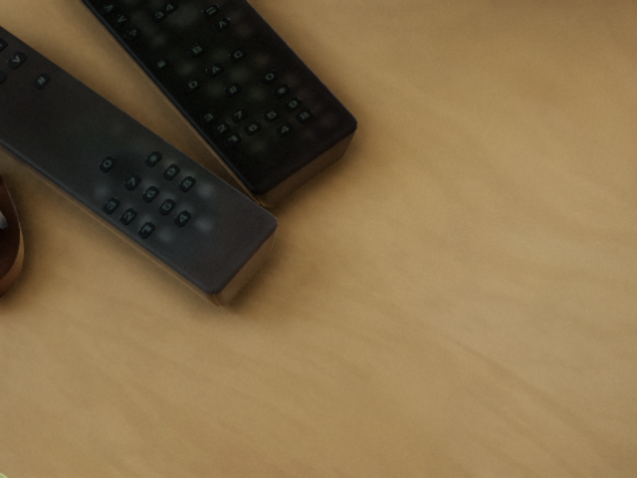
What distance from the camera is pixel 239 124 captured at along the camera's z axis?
2.197ft

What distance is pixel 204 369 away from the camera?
2.118ft

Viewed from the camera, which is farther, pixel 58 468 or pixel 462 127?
pixel 462 127

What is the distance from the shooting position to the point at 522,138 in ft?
2.304

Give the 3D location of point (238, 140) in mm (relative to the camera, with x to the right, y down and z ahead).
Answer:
(-34, -41, 666)

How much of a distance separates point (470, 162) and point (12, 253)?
0.201m

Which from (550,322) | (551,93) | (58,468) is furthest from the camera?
(551,93)

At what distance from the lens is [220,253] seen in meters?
0.638

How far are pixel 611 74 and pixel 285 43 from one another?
0.495ft

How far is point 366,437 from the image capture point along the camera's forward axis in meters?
0.637

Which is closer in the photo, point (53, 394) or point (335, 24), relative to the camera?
point (53, 394)

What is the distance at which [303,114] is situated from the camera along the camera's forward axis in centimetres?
67.3

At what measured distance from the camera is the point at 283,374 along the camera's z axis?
64.7 centimetres

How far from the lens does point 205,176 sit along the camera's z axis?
65.4 centimetres

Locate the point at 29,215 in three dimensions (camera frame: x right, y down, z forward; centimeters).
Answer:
(-12.2, -1.0, 67.1)

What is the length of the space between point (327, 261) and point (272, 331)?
4.0cm

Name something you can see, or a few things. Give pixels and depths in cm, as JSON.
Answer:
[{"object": "large black remote", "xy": [283, 120], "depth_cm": 67.2}, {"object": "small black remote", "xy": [110, 187], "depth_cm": 65.0}]

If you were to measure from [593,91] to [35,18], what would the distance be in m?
0.253
